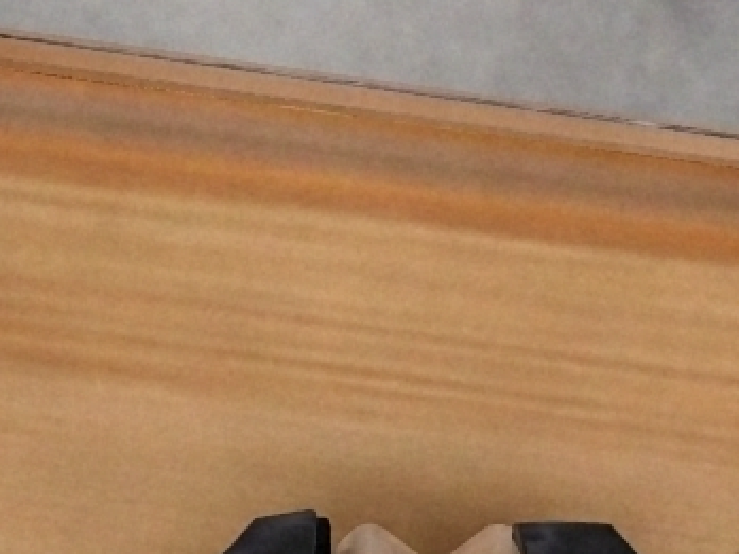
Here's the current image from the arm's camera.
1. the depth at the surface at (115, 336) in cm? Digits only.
24.0
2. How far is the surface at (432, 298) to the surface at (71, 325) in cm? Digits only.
5.3
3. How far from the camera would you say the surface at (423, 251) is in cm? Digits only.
23.9
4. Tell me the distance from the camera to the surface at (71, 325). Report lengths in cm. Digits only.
24.0
